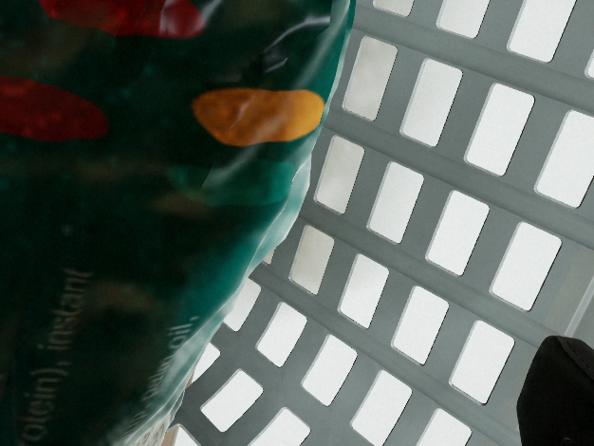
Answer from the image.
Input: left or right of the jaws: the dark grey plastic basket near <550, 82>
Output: right
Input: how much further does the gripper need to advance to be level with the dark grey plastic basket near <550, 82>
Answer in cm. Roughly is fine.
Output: 11
